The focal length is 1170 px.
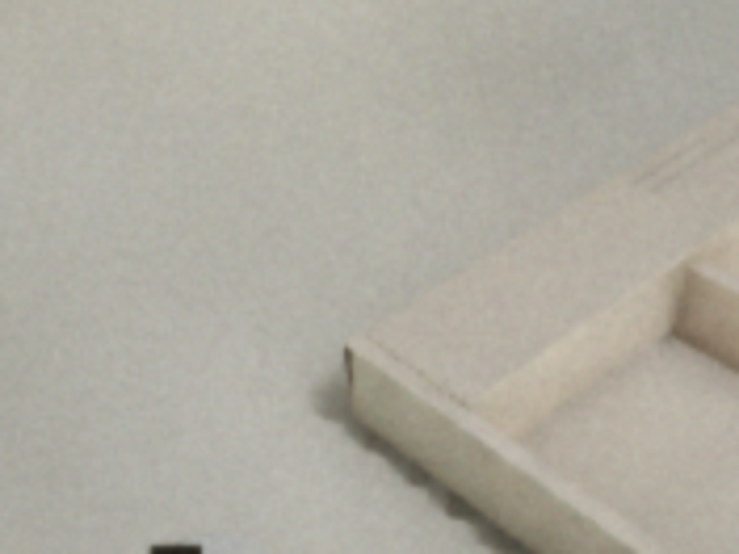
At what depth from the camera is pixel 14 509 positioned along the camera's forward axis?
28.7cm

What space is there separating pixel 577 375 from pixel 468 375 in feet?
0.130

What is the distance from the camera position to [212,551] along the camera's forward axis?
0.184 m

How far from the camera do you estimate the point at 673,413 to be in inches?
12.67

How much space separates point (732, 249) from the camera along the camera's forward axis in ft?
1.152

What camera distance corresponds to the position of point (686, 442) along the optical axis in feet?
1.029

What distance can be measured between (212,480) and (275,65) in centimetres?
21.9

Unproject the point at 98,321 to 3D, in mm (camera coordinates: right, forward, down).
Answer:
(-81, 346, 13)

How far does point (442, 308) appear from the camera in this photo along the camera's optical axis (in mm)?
312

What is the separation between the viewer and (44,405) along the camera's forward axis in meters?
0.317

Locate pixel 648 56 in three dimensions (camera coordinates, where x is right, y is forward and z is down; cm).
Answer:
(10.2, 47.4, -8.3)

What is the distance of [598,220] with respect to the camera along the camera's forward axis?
13.51 inches

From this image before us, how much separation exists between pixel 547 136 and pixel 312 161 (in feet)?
0.269

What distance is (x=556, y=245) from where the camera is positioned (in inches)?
13.14

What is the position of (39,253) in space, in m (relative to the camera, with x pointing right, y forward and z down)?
(-0.107, 0.371, -0.008)

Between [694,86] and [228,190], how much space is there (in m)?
0.176
